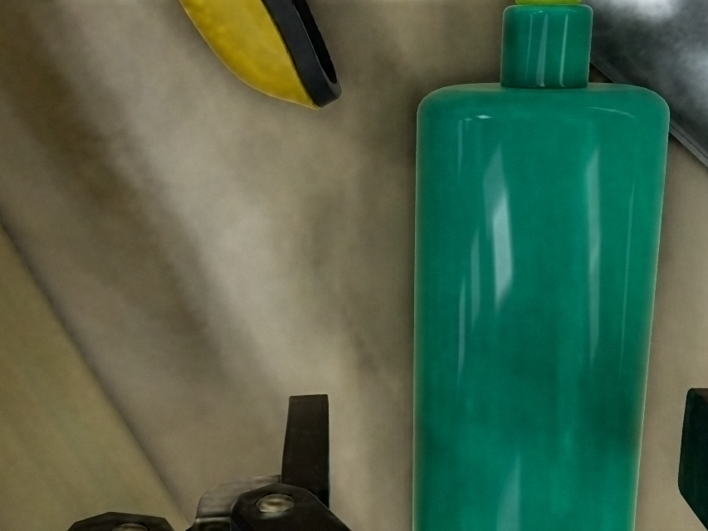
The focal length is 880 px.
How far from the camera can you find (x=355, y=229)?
0.186 meters

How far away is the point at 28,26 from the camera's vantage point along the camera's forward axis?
175mm

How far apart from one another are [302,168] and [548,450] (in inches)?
2.95

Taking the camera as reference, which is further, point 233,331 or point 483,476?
point 233,331

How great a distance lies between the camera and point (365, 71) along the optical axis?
0.583 ft

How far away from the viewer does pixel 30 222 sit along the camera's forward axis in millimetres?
185

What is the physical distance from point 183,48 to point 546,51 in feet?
0.235

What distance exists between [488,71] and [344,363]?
7.0 cm

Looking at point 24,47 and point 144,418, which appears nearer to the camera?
point 24,47

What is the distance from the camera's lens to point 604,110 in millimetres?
150

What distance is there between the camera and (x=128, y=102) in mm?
179

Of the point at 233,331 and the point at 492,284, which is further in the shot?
the point at 233,331

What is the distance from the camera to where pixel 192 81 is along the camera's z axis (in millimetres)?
178

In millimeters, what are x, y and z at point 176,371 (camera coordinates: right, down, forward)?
(-39, 23, 194)

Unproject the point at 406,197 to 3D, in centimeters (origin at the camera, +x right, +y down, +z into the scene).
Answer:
(1.1, -1.4, 18.5)

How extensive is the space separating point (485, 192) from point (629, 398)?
50 millimetres

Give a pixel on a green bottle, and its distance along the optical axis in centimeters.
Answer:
[545,354], 16.0 centimeters

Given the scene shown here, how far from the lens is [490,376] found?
0.163 m
